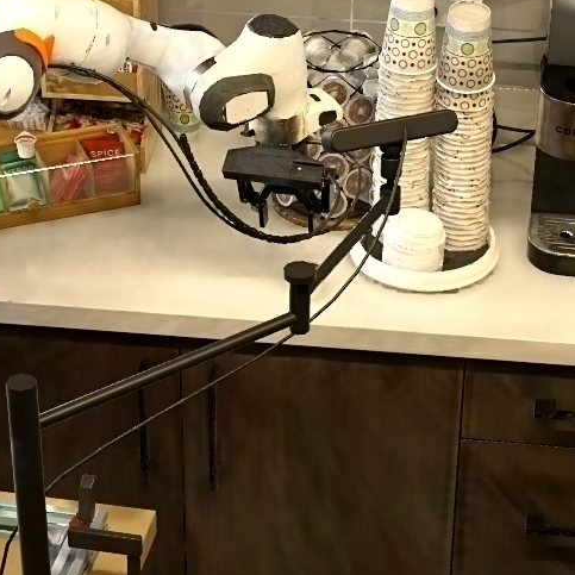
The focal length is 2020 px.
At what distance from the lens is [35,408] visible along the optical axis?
212.7 centimetres

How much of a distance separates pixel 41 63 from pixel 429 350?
0.79 meters

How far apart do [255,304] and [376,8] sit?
62.7 cm

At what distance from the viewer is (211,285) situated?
120.21 inches

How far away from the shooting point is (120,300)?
301.5 centimetres

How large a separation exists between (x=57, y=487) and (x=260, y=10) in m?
0.86

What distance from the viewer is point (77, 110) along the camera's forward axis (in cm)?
337.6

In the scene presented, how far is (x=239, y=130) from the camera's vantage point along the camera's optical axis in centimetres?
347.6

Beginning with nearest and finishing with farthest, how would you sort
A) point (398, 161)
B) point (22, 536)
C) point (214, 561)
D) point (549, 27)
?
point (22, 536) → point (398, 161) → point (549, 27) → point (214, 561)

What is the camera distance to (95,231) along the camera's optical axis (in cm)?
318.5

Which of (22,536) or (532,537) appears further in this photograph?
(532,537)

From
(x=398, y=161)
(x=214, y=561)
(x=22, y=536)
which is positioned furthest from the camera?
(x=214, y=561)

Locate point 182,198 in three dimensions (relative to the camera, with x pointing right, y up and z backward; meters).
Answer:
(-0.170, 0.145, -3.276)

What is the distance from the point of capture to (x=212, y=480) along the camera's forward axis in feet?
10.24

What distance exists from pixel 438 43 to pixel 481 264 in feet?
1.62

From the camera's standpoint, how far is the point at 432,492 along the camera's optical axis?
3.13 meters

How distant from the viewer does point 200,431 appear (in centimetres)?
311.9

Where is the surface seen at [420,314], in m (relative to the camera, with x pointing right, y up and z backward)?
(0.197, -0.041, -2.988)

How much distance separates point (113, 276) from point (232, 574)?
54.7cm

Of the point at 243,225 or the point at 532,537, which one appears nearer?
the point at 243,225

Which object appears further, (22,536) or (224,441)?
(224,441)

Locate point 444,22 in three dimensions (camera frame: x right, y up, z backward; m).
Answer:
(0.260, 0.439, -3.343)

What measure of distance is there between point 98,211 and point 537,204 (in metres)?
0.70
